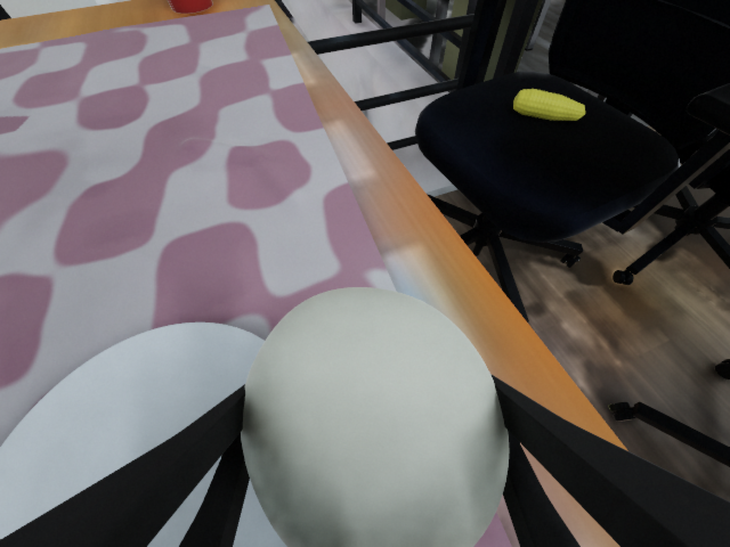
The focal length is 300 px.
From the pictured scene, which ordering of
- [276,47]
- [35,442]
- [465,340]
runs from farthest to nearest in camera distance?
[276,47] > [35,442] > [465,340]

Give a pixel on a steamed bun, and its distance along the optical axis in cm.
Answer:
[361,465], 7.0 cm

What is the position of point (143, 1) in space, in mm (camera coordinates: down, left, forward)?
(-482, 393, 539)

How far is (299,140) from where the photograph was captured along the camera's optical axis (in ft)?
0.995

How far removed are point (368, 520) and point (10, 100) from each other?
56.2 cm

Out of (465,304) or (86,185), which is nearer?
(465,304)

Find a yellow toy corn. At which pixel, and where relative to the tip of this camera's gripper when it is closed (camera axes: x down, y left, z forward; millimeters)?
(530,106), offset (-425, -380, 594)

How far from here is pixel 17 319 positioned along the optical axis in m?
0.203

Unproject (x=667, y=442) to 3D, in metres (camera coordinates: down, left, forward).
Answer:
(0.452, -0.809, 0.814)

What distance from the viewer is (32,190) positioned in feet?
0.881

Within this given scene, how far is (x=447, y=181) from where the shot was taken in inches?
52.06

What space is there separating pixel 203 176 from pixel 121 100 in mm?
189

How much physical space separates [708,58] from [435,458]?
3.159 ft

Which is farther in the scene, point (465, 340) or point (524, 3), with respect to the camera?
point (524, 3)

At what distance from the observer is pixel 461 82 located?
84.6 centimetres

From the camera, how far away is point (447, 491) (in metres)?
0.071

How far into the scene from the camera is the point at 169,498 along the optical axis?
5.9cm

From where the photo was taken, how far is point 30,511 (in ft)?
0.462

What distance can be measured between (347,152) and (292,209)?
0.301 feet
